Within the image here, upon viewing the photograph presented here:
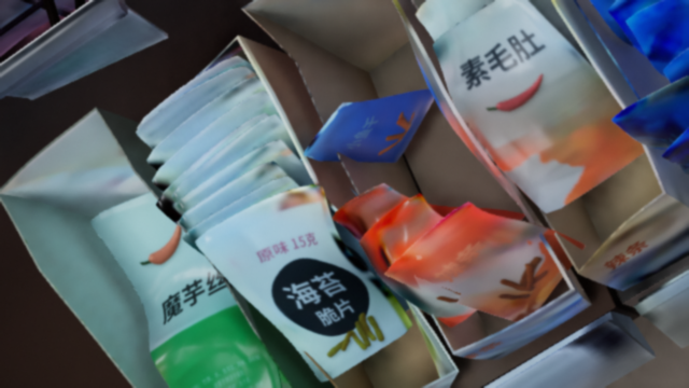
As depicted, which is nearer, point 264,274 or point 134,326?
point 264,274

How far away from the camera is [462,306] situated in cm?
131.9

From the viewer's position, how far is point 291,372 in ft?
4.420

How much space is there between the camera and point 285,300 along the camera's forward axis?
4.377 ft

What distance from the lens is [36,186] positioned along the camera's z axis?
1398mm

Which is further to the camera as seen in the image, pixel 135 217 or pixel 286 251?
pixel 135 217

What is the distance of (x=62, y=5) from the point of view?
1531mm

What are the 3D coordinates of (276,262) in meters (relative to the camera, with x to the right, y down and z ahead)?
(-0.033, 0.033, 1.321)

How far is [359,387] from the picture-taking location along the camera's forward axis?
1.388 metres

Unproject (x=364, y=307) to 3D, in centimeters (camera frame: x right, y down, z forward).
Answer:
(1.0, 5.5, 133.4)

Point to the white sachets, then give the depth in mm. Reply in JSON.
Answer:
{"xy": [254, 255], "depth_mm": 1321}

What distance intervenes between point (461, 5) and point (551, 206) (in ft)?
0.343

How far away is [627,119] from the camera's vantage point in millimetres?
1222

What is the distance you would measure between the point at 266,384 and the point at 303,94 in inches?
5.70

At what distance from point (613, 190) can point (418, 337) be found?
0.128 m

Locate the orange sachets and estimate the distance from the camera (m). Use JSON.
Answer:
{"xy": [469, 262], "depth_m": 1.284}

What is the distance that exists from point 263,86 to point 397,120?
0.077 meters

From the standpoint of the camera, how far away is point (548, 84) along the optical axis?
1.280 metres
